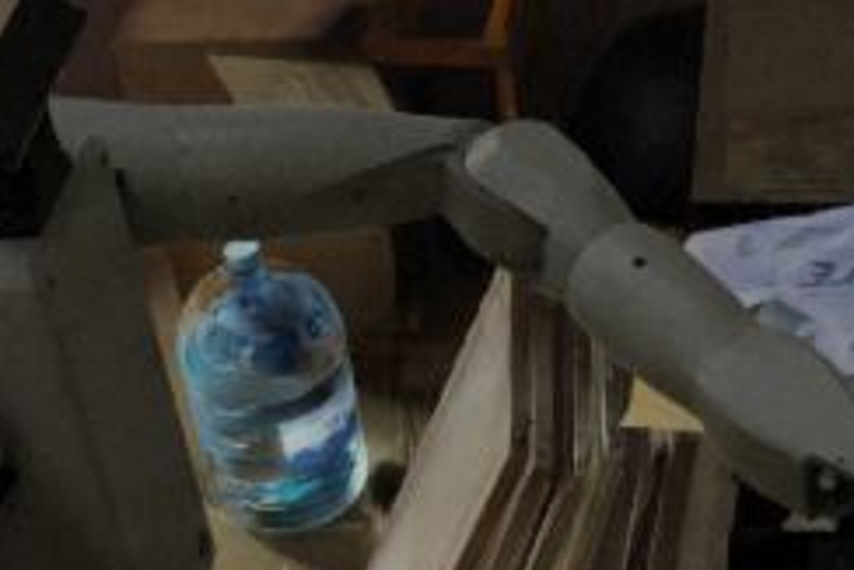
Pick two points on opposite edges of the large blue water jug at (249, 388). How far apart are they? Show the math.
Actual span ≈ 26.2 cm
Edge pixels: (189, 404), (349, 364)
Apparent span = sqrt((349 - 189)^2 + (404 - 364)^2) = 165 px
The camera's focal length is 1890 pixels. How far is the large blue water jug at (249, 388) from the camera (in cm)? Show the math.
Depth = focal length * actual span / apparent span = 1890 * 26.2 / 165 = 300.1 cm
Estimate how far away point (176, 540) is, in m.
1.522
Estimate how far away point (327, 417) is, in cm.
301.5
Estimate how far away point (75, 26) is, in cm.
126.7
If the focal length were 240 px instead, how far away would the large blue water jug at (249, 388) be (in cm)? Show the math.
Depth = focal length * actual span / apparent span = 240 * 26.2 / 165 = 38.1 cm
